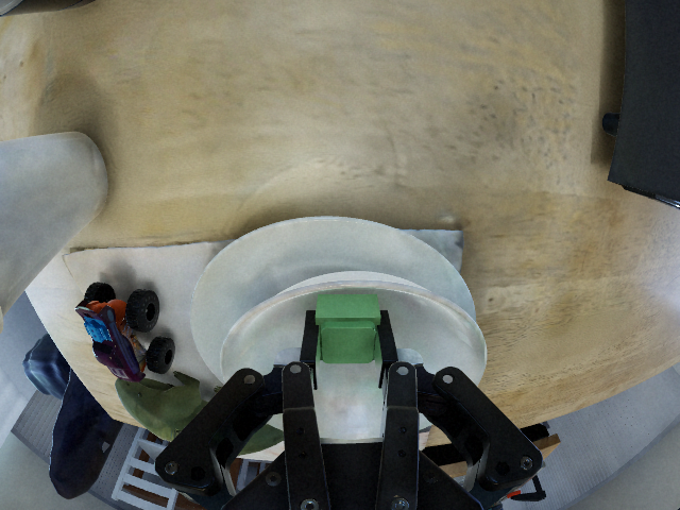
(1) Which one's further back, the spot at (x=570, y=307) or the green block @ (x=355, y=327)? Reply in plain English.
Solution: The spot at (x=570, y=307) is farther.
(2) Camera distance of the spot at (x=66, y=436) (millimetres)? Reply in plain English.
Solution: Close to 393 millimetres.
(3) What's the camera's distance to the toy monster truck @ (x=141, y=305) (millimetres)? Reply in plain English.
Solution: It's roughly 153 millimetres from the lens.
(4) What distance is the spot at (x=153, y=109) from the camera at (millimetres)? Reply in plain English.
Solution: The depth is 121 millimetres.
